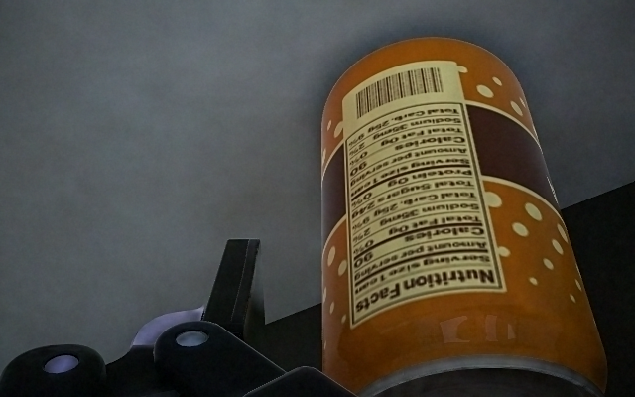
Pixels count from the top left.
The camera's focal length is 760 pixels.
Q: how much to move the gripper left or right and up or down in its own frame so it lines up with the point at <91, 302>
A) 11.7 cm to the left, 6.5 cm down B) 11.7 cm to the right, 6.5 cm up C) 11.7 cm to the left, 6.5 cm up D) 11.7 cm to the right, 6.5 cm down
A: A
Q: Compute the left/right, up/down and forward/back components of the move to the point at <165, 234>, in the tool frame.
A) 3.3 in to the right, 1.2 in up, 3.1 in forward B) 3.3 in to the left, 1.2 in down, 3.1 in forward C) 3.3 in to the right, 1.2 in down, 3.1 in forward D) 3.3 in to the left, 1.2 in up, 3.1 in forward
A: B
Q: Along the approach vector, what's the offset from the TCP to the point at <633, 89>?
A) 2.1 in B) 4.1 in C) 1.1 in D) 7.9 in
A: A
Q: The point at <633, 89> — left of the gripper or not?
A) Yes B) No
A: B
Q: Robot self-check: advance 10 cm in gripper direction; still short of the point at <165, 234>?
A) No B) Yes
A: A
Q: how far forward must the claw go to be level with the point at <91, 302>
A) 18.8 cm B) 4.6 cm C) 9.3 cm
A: C
